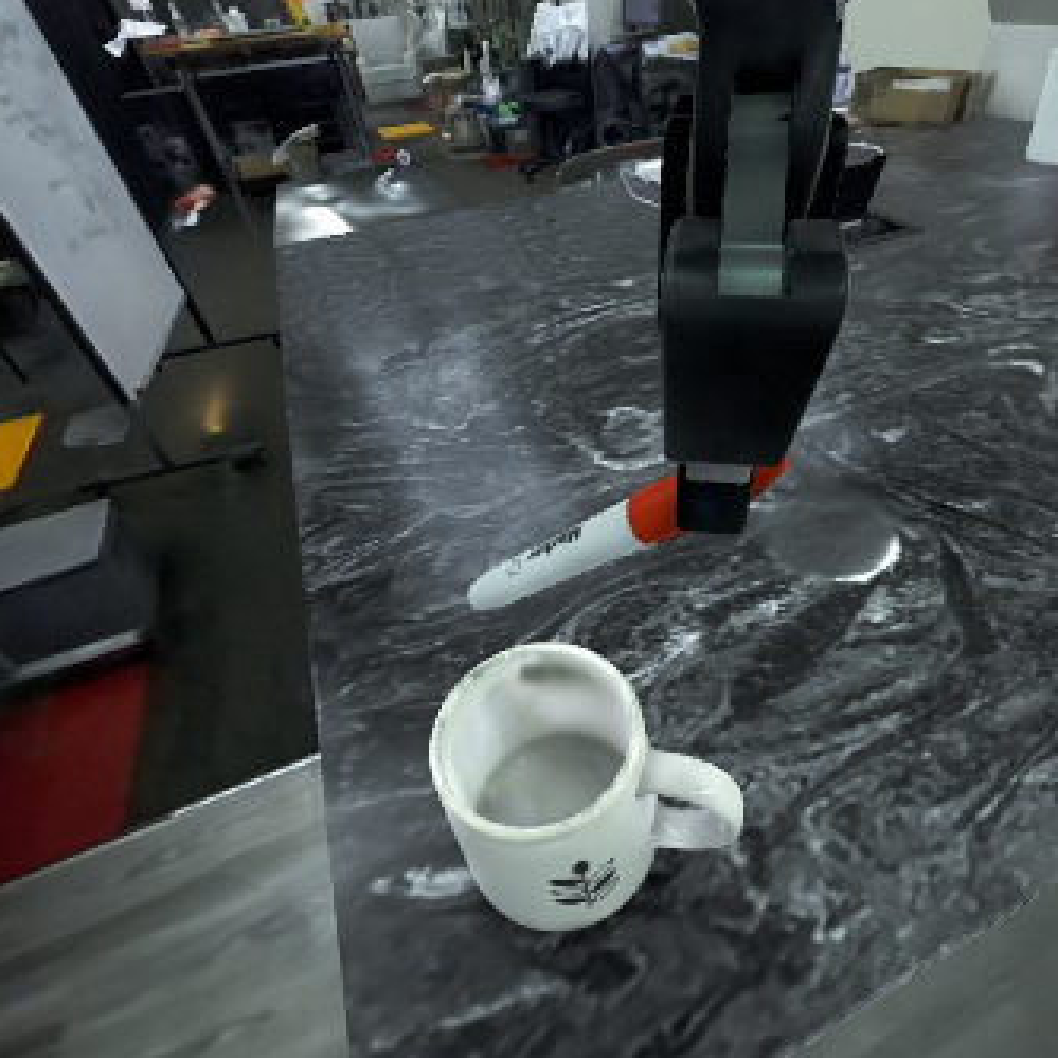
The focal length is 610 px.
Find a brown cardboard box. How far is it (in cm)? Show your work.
Position in the image: (954, 87)
Endpoints: (851, 91), (975, 99)
Span in the image = √((975 − 851)² + (99 − 91)²) = 124 px
True span ≈ 27.7 cm
Distance from the camera = focal length × true span / span in the image = 610 × 27.7 / 124 = 136.3 cm
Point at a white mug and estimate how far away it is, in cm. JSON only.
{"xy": [548, 859], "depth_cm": 23.1}
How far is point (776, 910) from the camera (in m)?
0.291
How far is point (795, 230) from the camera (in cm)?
9.4
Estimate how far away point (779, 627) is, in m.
0.410
